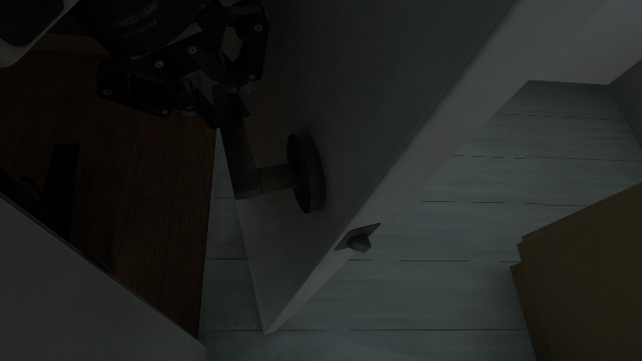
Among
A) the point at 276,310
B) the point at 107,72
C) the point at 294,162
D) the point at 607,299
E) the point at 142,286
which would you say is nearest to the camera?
the point at 107,72

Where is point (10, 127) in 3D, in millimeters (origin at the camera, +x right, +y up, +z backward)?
(-1063, 180, -1238)

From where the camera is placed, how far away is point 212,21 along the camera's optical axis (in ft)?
0.795

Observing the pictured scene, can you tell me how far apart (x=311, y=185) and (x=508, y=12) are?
0.662 feet

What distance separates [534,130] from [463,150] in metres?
0.352

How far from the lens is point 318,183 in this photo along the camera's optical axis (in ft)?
0.967

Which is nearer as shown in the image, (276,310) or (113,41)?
(113,41)

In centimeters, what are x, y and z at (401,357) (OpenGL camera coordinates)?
(22.5, -50.2, -120.3)

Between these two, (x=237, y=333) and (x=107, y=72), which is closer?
(x=107, y=72)

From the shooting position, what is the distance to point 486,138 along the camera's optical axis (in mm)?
1601

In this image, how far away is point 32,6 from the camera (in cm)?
14.8

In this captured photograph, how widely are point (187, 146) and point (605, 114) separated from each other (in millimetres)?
1759

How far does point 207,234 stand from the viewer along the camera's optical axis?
1.231m

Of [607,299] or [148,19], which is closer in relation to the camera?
[148,19]

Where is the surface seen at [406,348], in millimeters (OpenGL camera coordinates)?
(242, -480, -1217)

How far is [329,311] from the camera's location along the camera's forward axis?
121.3 cm

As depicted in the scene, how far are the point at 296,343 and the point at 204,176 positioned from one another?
1.942 ft

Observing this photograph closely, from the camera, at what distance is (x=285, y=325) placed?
46.17 inches

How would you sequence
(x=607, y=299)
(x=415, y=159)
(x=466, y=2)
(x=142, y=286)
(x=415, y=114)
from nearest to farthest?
1. (x=466, y=2)
2. (x=415, y=114)
3. (x=415, y=159)
4. (x=607, y=299)
5. (x=142, y=286)

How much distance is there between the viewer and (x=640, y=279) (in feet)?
3.071

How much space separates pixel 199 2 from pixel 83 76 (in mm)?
1441

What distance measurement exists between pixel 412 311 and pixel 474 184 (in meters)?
0.536

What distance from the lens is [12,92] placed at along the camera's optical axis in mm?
1291
